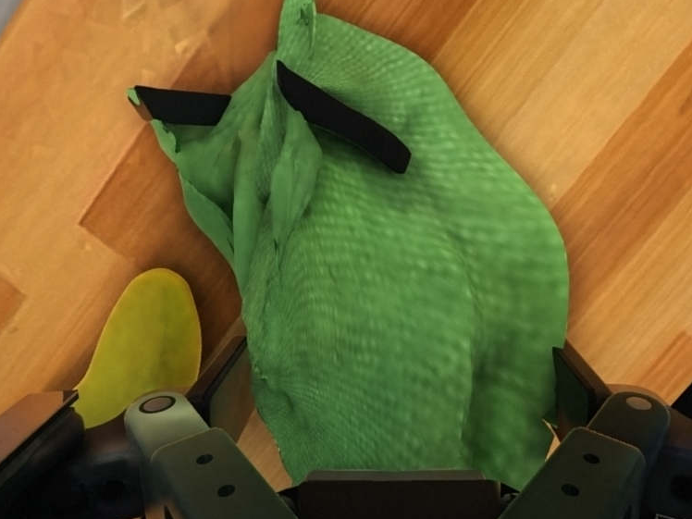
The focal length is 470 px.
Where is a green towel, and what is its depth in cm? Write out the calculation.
Location: (369, 193)
Edges: (242, 301), (527, 184)
Apparent size = √((527 − 242)² + (301 − 184)²) = 308 px
Physical size ≈ 8.7 cm
Depth = focal length × physical size / apparent size = 470 × 8.7 / 308 = 13.3 cm
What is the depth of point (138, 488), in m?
0.092
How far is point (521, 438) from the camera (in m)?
0.121
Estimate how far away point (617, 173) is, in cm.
15.1
